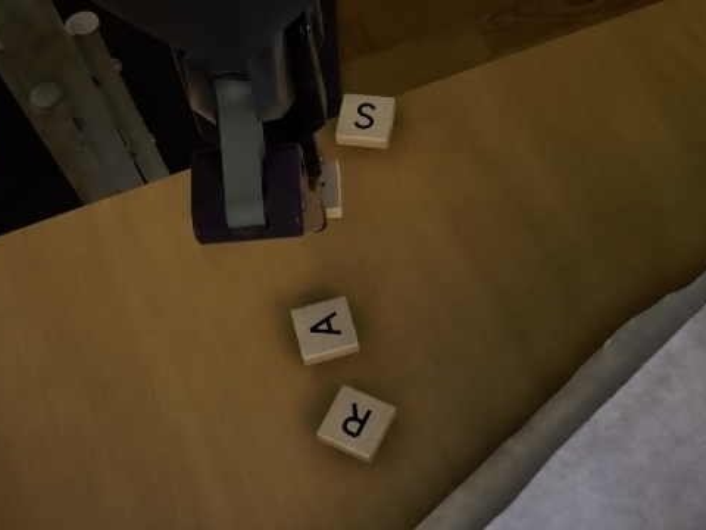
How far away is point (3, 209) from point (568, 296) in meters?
1.031

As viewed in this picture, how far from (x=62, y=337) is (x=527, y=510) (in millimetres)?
171

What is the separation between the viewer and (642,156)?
0.441 m

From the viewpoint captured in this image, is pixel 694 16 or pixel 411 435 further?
pixel 694 16

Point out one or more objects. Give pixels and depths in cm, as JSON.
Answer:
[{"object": "letter tile", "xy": [328, 340], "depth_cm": 41.3}]

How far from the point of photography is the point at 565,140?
0.448 m

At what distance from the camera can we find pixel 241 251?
17.30 inches

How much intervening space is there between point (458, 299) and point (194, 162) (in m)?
0.144

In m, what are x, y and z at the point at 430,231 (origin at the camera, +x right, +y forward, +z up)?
(0.027, 0.436, 0.011)

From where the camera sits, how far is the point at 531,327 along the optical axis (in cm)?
41.5

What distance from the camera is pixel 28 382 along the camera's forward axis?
424 millimetres

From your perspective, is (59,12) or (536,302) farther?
(59,12)

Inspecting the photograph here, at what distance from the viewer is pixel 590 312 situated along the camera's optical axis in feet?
1.363

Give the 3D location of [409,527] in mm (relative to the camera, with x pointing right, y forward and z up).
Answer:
(17, 387, -81)

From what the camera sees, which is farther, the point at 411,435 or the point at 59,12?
the point at 59,12

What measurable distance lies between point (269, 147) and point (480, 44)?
1120 mm

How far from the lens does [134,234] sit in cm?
44.7

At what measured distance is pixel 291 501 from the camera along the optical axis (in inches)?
15.55
